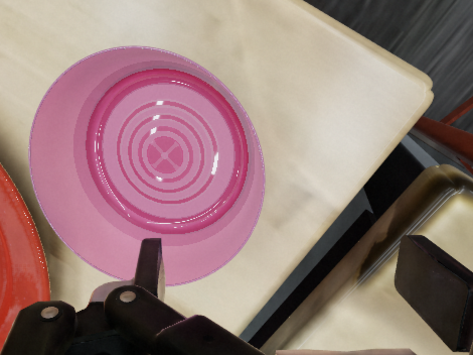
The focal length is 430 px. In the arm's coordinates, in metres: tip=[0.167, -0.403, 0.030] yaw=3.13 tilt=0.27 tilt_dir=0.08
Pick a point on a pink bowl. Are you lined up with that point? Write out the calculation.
Pink bowl: at (155, 126)
Spot straight below the gripper: (281, 183)
Error right in the picture: about -0.070 m
Error up in the picture: about 0.029 m
Picture right, in the arm's axes = (cos(yaw), sin(yaw)) = (cos(3.13), sin(3.13)) = (-1.000, 0.012)
Picture up, in the arm's axes = (-sin(yaw), cos(yaw)) = (-0.012, -1.000)
Move = error right * picture right + error up * picture up = -0.070 * (-1.000, 0.012) + 0.029 * (-0.012, -1.000) = (0.070, -0.030) m
Target = tip + move = (0.167, -0.403) + (0.070, -0.030) = (0.237, -0.433) m
Length of the move = sqrt(0.070^2 + (-0.030)^2) = 0.076 m
Lined up (within 0.02 m)? 0.076 >= 0.02, so no
